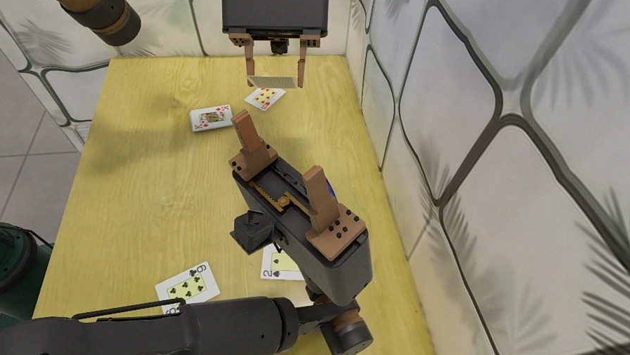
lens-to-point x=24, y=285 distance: 649 mm
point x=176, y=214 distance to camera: 631 mm
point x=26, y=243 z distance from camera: 642 mm
